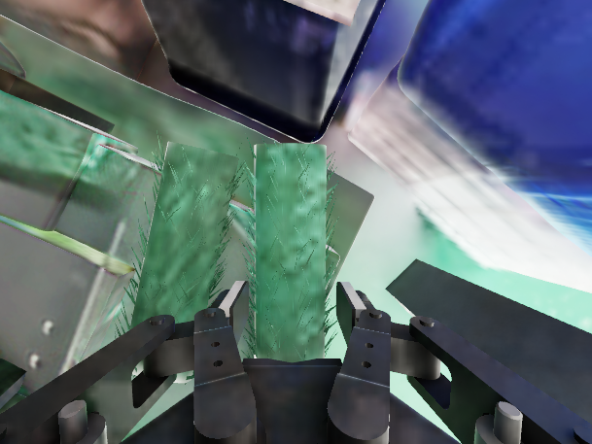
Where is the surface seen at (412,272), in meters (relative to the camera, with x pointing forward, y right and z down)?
(0.784, 0.354, 0.151)

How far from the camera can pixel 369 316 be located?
106mm

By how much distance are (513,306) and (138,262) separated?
0.58 m

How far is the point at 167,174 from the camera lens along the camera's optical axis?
0.15 m

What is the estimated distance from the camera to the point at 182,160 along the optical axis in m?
0.15

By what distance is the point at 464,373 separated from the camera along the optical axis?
7.7 cm

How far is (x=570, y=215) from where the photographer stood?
395 millimetres

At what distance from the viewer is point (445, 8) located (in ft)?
0.83

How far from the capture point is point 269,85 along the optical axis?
59.6 cm

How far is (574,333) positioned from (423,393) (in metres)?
0.45

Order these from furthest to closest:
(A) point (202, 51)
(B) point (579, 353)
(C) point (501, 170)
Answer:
(A) point (202, 51) → (C) point (501, 170) → (B) point (579, 353)

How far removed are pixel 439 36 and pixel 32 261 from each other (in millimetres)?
411

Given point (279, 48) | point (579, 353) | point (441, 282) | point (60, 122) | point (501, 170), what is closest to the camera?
point (60, 122)

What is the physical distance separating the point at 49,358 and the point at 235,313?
0.375ft

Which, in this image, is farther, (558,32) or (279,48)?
(279,48)

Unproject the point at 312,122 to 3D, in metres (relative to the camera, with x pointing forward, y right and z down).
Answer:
(0.683, 0.044, -0.273)

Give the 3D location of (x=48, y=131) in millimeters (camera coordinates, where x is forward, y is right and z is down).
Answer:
(140, -140, -51)

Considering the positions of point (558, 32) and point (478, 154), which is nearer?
point (558, 32)

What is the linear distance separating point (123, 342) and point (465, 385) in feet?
0.35

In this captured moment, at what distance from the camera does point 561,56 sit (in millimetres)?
221

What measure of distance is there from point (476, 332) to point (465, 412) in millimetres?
510

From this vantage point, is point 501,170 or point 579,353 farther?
point 501,170

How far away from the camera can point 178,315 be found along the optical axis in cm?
15.2
